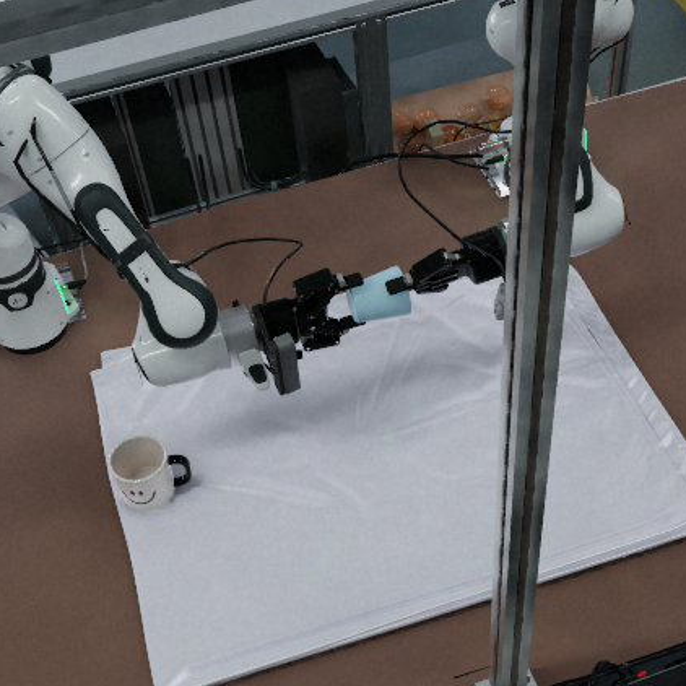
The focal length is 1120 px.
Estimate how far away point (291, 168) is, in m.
3.22
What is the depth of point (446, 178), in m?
2.28
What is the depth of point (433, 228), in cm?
218.7
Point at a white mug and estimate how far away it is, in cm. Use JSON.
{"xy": [147, 459], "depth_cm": 184.9}
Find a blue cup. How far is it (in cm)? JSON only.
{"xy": [369, 296], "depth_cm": 167.0}
